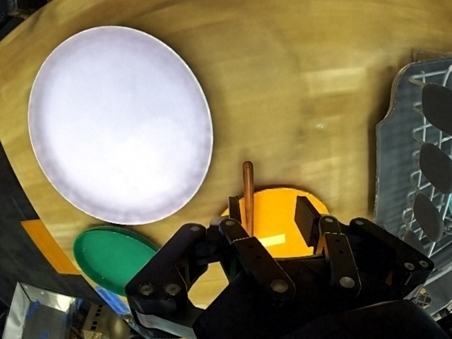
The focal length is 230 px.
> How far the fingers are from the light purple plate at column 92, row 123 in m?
0.218 m.
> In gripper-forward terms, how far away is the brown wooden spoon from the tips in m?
0.090 m.
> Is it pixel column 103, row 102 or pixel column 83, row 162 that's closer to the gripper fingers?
Pixel column 103, row 102.
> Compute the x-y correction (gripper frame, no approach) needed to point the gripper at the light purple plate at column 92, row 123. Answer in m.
Left 0.189 m and up 0.061 m.
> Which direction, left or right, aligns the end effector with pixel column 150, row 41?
Left.
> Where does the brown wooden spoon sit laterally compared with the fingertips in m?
Left 0.005 m.
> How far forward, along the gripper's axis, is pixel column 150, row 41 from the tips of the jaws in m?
0.071 m.
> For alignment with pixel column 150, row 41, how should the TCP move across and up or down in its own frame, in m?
Left 0.106 m and up 0.143 m.
